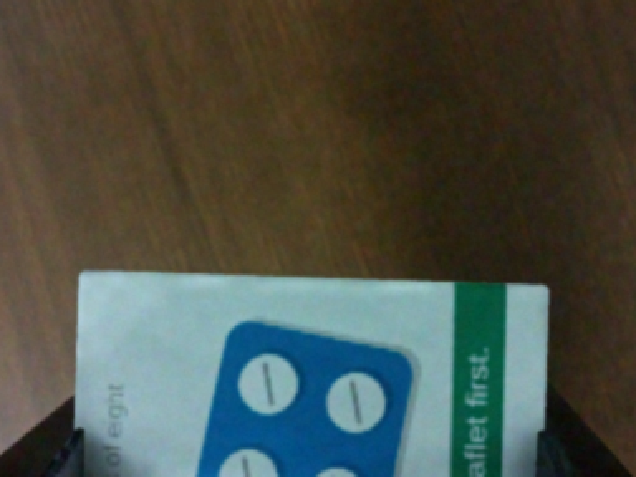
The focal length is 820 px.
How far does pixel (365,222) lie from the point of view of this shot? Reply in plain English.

Depth: 191 millimetres.

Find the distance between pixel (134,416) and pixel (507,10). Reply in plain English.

Approximately 141 millimetres.

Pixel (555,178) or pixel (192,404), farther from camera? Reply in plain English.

I'd go with pixel (555,178).

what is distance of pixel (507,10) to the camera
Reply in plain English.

About 189 millimetres from the camera.

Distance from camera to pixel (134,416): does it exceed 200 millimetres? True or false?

false

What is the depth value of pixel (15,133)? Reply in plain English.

The camera is 197 millimetres from pixel (15,133).

